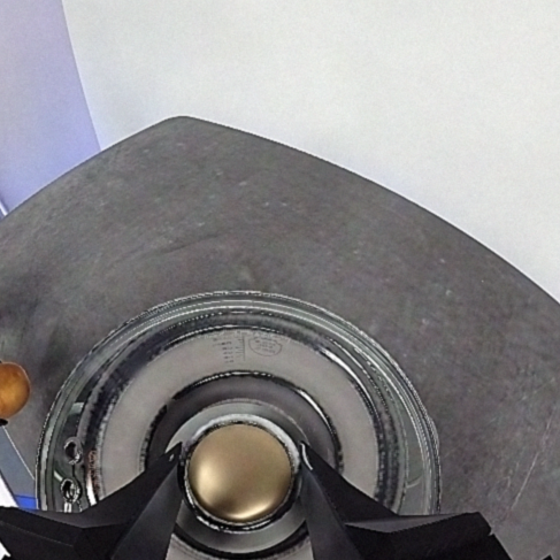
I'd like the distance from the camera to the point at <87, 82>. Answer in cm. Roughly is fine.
approx. 96 cm
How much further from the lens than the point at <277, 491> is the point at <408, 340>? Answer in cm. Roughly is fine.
approx. 30 cm
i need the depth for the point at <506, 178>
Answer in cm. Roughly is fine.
approx. 44 cm
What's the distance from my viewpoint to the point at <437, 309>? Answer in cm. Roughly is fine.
approx. 43 cm
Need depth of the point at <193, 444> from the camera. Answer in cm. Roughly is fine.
approx. 10 cm
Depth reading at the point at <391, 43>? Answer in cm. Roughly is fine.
approx. 41 cm
